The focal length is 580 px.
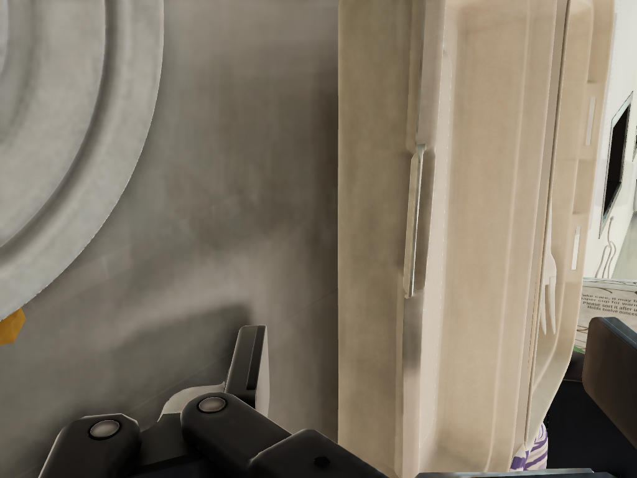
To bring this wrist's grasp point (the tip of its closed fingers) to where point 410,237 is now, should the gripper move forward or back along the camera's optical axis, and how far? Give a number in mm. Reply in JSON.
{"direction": "back", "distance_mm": 51}

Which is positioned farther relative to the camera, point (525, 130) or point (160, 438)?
point (525, 130)

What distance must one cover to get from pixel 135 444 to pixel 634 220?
1.637 m

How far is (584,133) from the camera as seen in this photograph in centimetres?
37.1

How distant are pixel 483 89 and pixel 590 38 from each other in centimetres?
16.9

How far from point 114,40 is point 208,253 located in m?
0.057

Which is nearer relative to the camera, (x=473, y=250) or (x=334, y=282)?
(x=334, y=282)

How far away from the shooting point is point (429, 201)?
0.120m

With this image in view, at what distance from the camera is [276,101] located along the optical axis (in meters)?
0.155

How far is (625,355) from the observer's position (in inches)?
5.43

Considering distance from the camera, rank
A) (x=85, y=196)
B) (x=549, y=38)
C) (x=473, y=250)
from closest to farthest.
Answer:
(x=85, y=196) < (x=549, y=38) < (x=473, y=250)

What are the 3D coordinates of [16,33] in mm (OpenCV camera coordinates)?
(-48, -33, 93)

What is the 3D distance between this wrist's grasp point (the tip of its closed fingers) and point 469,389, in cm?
11.6

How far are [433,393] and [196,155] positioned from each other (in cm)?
16.5

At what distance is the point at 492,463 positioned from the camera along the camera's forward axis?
0.272 m

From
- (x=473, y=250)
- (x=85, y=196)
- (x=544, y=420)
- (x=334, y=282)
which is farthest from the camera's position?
(x=544, y=420)

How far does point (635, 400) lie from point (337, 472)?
0.086m

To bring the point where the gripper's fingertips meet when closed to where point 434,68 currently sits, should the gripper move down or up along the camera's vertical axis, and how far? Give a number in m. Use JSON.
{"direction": "up", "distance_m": 0.060}

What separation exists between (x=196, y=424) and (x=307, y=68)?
0.104 metres

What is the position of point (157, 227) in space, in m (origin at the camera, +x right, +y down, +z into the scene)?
(-0.035, -0.002, 0.125)

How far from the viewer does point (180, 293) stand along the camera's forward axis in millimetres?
134

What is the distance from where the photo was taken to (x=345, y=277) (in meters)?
0.153

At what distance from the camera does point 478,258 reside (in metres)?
0.251

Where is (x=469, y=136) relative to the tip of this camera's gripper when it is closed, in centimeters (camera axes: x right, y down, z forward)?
(3.3, -6.9, 6.9)

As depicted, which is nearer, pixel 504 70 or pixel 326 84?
pixel 326 84

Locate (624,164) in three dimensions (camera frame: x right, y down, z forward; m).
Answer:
(0.588, -0.144, 1.117)

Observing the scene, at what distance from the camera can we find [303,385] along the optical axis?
0.614 feet
